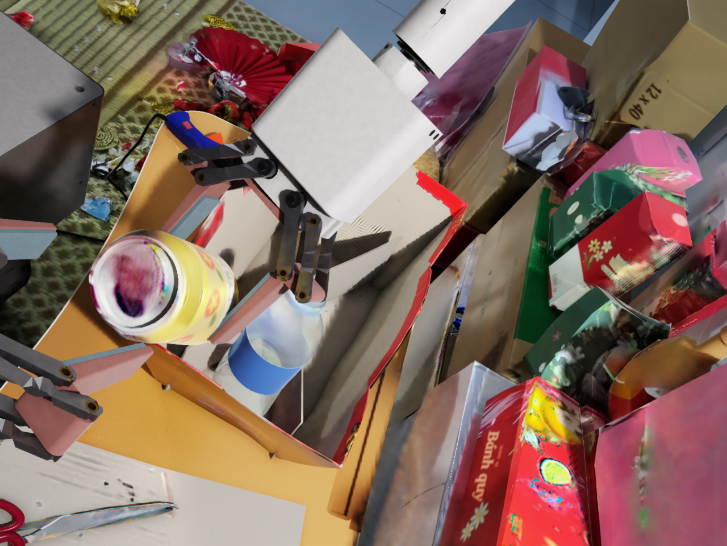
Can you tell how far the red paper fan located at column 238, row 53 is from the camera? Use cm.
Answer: 142.9 centimetres.
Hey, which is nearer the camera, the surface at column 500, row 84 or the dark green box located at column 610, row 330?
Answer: The dark green box located at column 610, row 330.
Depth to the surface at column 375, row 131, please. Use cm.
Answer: 41.2 centimetres.
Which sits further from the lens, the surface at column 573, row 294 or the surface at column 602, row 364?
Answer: The surface at column 573, row 294.
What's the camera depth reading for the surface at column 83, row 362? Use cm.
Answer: 31.5 centimetres.
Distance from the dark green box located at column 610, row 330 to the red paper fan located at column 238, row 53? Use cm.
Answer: 101.9 centimetres.
